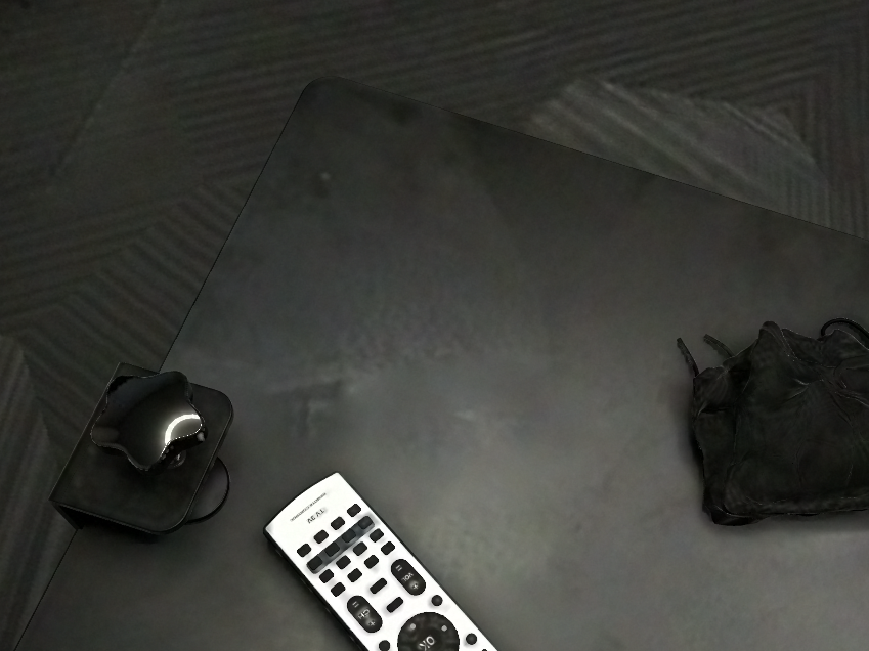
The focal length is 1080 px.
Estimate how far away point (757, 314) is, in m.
0.636
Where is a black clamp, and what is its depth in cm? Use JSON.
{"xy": [156, 418], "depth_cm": 47.7}
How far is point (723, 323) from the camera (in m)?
0.632
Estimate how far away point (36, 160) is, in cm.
161.4
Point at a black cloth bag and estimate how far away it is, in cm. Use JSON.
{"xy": [767, 418], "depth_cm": 58.1}
